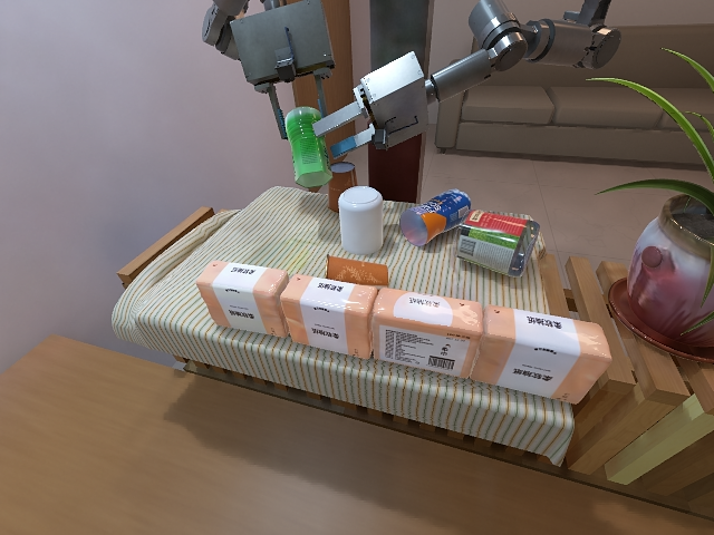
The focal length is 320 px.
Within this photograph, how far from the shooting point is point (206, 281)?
392 mm

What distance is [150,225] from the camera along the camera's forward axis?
1085mm

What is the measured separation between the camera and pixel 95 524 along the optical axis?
0.53m

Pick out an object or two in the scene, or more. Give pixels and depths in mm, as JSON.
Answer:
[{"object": "orange tissue pack", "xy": [569, 367], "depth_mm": 308}, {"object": "green plastic bottle", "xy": [297, 130], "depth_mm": 528}, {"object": "blue soda bottle", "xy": [449, 214], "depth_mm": 550}]

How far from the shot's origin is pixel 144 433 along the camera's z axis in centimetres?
64.2

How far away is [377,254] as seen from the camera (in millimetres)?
556

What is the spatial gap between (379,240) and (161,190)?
93.1 cm

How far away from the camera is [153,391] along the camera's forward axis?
0.71 m

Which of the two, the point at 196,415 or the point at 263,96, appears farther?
the point at 263,96

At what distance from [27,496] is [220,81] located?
1366 millimetres

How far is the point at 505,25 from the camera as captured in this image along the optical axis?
462mm

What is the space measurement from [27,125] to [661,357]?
4.186ft

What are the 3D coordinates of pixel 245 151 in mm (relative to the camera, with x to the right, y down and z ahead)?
(-526, -553, 1515)

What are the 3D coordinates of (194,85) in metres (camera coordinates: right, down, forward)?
(-0.596, -0.670, 1.172)

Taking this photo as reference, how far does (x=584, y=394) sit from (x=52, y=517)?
831 mm

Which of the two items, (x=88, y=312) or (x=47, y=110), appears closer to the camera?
(x=47, y=110)

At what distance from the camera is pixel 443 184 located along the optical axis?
7.792ft

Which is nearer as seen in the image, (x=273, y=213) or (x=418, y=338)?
(x=418, y=338)
